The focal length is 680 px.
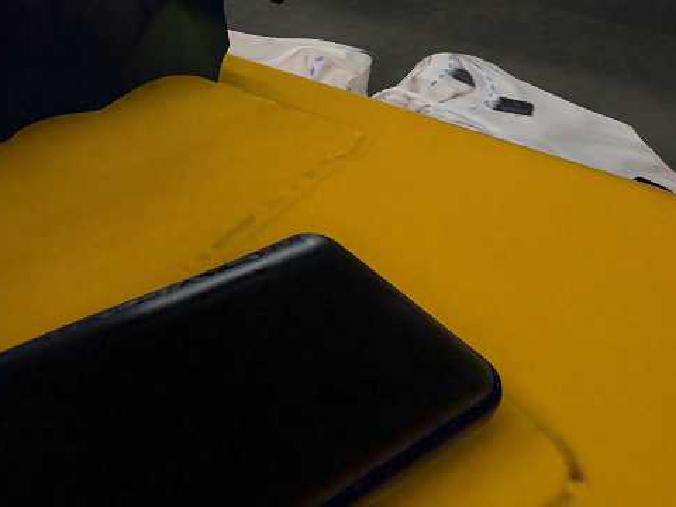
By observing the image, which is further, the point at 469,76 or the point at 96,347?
the point at 469,76

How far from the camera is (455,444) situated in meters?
0.164

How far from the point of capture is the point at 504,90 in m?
0.684

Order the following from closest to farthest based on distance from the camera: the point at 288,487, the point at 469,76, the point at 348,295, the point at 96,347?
1. the point at 288,487
2. the point at 96,347
3. the point at 348,295
4. the point at 469,76

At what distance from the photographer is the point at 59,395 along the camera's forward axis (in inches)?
6.08

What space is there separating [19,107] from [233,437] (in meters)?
0.179

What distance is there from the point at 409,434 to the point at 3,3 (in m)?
0.203

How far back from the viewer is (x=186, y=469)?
143 millimetres

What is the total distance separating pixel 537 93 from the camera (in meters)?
0.698

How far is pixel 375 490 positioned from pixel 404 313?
0.055 m

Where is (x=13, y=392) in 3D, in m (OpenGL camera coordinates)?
(-0.075, -0.032, -0.154)

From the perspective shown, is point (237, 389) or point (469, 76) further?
point (469, 76)

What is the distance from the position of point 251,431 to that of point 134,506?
0.030m

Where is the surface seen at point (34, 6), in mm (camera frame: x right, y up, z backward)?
(-113, 92, -247)

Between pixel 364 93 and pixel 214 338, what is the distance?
0.776 m

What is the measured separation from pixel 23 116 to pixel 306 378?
0.175 m

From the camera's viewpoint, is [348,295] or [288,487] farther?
[348,295]

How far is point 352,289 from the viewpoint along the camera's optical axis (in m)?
0.195

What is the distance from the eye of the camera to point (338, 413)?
15.9 cm

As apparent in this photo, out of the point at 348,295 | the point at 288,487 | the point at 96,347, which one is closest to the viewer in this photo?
the point at 288,487

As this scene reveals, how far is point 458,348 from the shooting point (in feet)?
0.592

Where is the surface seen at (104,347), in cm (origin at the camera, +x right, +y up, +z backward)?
(-5.8, -2.4, -16.8)

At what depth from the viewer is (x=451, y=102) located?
61.4 centimetres
